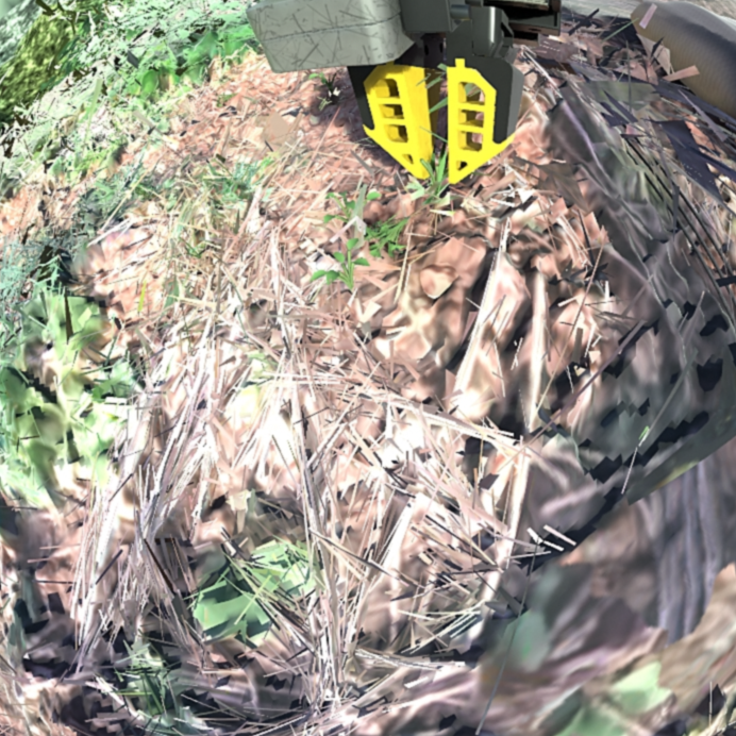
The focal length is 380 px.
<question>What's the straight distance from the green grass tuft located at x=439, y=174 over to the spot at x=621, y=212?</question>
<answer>Around 11.9 cm, point to point.</answer>
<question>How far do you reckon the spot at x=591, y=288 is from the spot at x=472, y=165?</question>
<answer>roughly 8.7 cm</answer>
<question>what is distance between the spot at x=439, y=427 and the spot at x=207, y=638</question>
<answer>My estimate is 16.8 cm.</answer>
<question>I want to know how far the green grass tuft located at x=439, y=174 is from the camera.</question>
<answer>About 16.2 cm.</answer>
